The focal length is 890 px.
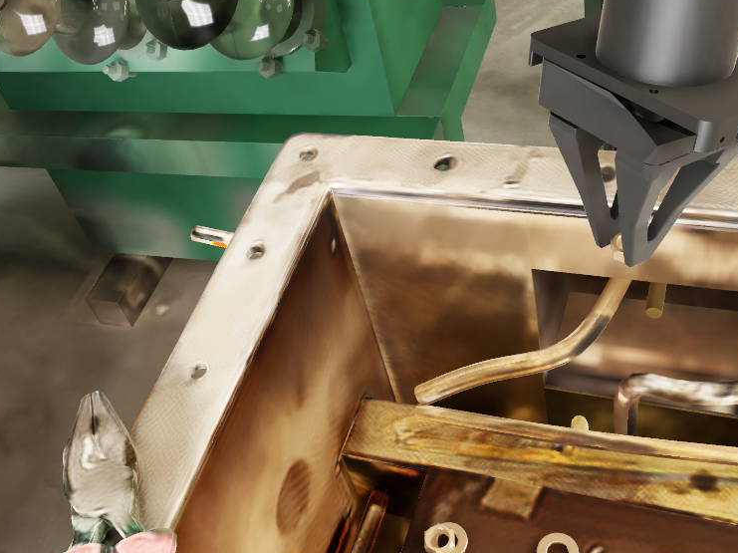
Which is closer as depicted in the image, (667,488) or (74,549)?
(74,549)

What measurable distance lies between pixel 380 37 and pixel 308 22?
14.1 centimetres

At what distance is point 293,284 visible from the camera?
50.3cm

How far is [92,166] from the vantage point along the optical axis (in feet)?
4.899

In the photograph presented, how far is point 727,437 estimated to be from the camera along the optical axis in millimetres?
581

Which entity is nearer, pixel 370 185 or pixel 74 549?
pixel 74 549

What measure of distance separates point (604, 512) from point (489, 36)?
115.2cm

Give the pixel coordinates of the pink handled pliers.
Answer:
[93, 487]

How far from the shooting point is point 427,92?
1.336 m

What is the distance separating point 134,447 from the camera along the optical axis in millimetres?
439

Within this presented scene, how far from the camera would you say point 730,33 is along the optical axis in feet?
1.134

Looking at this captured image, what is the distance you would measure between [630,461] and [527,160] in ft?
0.628

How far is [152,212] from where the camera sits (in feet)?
5.427

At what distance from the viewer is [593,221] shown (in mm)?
428

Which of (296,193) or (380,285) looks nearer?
(296,193)

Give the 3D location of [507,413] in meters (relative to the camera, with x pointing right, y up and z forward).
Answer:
(0.100, -0.099, 0.647)

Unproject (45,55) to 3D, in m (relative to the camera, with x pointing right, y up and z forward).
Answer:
(-0.467, 0.319, 1.291)

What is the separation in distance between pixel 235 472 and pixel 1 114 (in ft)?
4.209
